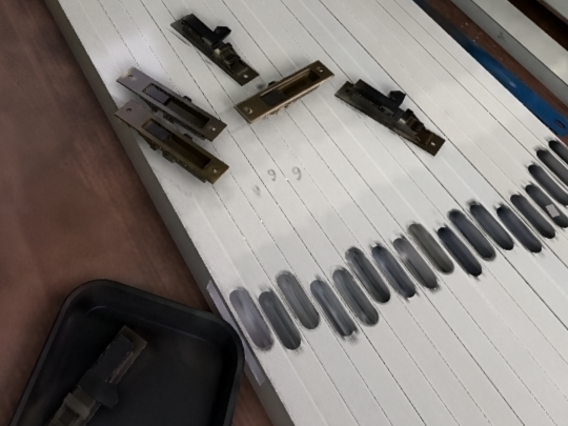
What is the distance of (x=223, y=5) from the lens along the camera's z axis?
1.809 feet

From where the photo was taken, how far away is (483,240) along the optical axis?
19.00 inches

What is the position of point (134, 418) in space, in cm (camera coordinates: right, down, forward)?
(-10.3, 13.8, 39.3)

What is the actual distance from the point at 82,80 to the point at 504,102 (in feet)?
1.322

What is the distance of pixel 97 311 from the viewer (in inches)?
16.50

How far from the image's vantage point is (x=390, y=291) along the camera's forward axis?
438 millimetres

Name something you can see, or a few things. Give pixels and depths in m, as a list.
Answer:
- brown latch [144, 86]: 0.464 m

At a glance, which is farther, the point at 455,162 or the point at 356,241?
the point at 455,162

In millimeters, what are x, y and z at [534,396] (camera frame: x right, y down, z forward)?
(162, 118, 425)

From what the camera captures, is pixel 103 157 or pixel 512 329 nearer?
pixel 512 329

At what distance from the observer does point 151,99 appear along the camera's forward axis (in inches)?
18.06

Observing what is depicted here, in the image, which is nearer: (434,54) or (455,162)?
(455,162)

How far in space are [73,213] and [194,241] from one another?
11.5 cm

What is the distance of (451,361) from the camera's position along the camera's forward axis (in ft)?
1.390

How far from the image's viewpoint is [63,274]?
1.407 ft

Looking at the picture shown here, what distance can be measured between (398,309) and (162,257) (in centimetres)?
18.1

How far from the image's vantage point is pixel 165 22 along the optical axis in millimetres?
524

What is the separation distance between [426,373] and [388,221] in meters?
0.114
